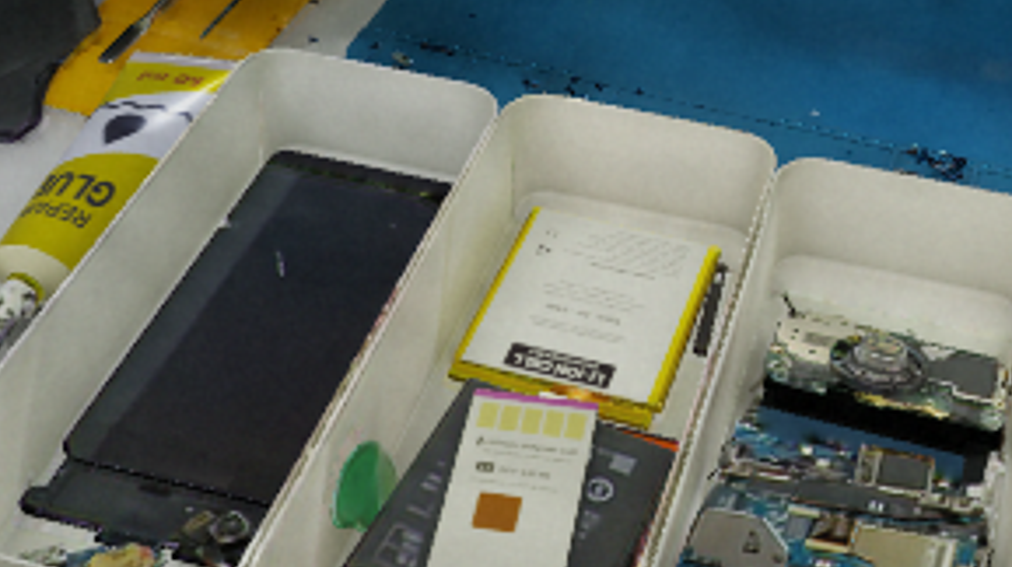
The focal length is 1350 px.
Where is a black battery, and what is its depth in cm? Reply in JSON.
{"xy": [604, 512], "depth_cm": 35.6}
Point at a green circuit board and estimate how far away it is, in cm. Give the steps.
Position in the image: (796, 348)
Opposite edges: (774, 341), (1007, 396)
Size in pixels = √((1007 - 774)² + (396 - 341)²) = 239 px
True size ≈ 6.8 cm
Depth = focal length · true size / size in pixels = 1350 · 6.8 / 239 = 38.4 cm
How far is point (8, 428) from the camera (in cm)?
35.7
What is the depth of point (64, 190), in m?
0.42
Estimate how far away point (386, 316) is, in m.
0.37
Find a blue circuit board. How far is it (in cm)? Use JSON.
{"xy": [880, 537], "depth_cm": 34.0}
